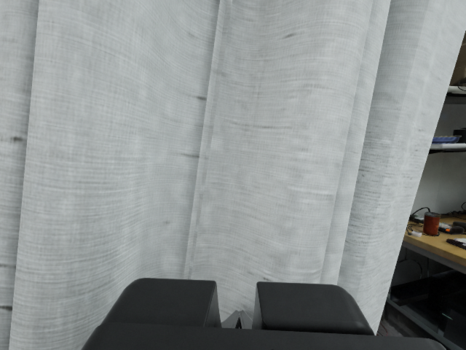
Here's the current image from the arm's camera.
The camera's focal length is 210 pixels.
I can touch the surface at (216, 29) with my fingertips by moving 1.6 centimeters left, 17.6 centimeters up and 4.0 centimeters forward.
To reach the surface at (373, 190), the hand has to go right.
I need to move sideways to line up with the surface at (368, 42), and the move is 8.1 centimeters right.
In the gripper's forward direction, the gap from the tips to the surface at (368, 42) measures 5.5 centimeters.
The forward distance from the fingertips along the tool axis to the surface at (373, 190) is 9.6 centimeters.
In the gripper's own frame, the surface at (368, 42)'s up/down displacement from the approach line is 17.1 centimeters up.
